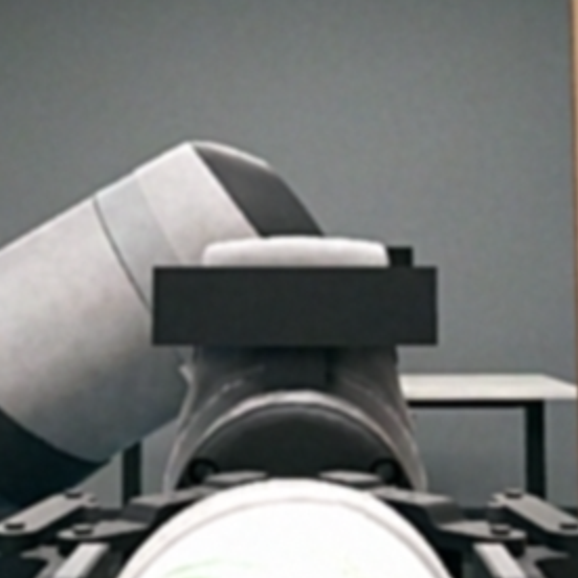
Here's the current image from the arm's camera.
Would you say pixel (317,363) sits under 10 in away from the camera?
no
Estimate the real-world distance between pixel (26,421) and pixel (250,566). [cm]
31.5 cm
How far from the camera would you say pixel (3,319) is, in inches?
19.2 in
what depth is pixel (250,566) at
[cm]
18.7 cm
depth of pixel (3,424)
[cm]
48.5 cm
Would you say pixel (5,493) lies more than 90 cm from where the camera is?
no
